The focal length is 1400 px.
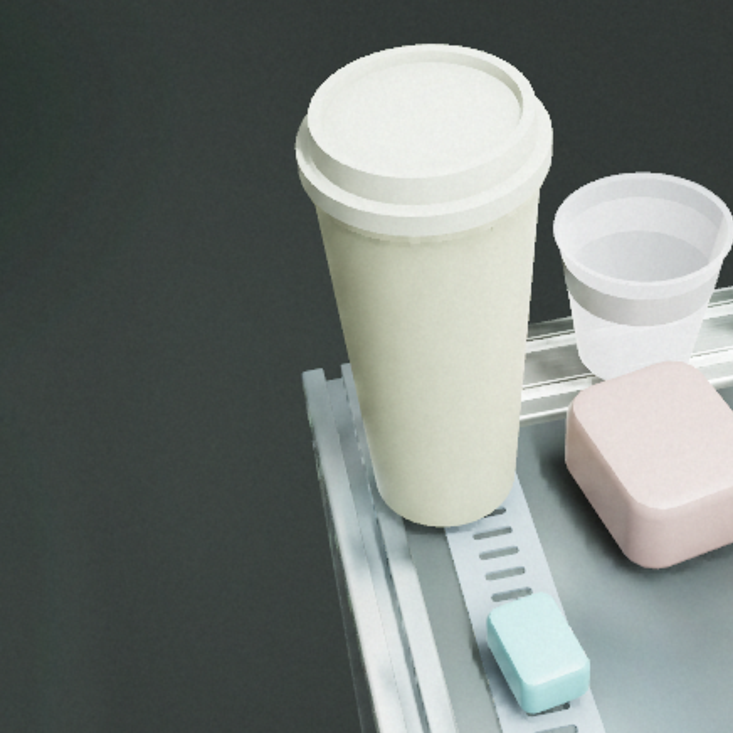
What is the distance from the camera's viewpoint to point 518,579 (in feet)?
1.860

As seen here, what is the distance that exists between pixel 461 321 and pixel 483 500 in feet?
0.359

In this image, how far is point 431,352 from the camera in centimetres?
50.1

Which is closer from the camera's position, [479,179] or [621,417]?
[479,179]

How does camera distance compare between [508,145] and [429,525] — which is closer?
[508,145]

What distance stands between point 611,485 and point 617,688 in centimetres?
7.9

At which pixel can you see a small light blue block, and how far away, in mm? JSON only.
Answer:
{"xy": [543, 678], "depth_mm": 503}

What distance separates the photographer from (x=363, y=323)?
50.4cm

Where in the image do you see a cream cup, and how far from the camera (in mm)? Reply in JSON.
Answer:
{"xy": [407, 259], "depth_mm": 469}

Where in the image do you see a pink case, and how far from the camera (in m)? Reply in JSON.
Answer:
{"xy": [636, 441], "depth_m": 0.554}

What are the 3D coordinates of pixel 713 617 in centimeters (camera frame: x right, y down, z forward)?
(13.8, 10.0, 54.8)

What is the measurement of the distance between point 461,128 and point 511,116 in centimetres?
1.8

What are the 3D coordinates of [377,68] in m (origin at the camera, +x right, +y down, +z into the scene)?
(0.004, -0.104, 0.497)

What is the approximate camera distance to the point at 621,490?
0.542 metres

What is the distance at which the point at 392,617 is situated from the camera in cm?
57.1

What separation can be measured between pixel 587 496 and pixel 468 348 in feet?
0.368

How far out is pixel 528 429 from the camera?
2.064 feet

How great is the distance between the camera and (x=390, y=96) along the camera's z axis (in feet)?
1.596

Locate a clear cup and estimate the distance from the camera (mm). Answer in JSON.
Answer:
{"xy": [631, 288], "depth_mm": 580}

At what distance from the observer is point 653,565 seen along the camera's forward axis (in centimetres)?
55.2
